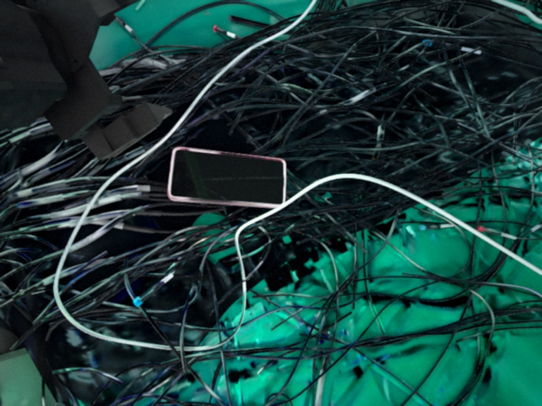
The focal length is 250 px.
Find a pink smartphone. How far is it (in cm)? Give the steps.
Location: (241, 176)
Opposite edges: (170, 173), (285, 184)
Apparent size = √((285 - 170)² + (184 - 173)²) = 116 px
True size ≈ 16.3 cm
Distance = focal length · true size / apparent size = 250 · 16.3 / 116 = 35.1 cm
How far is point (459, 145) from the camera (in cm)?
47.7
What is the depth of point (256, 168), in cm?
36.8
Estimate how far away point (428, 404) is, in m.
0.395
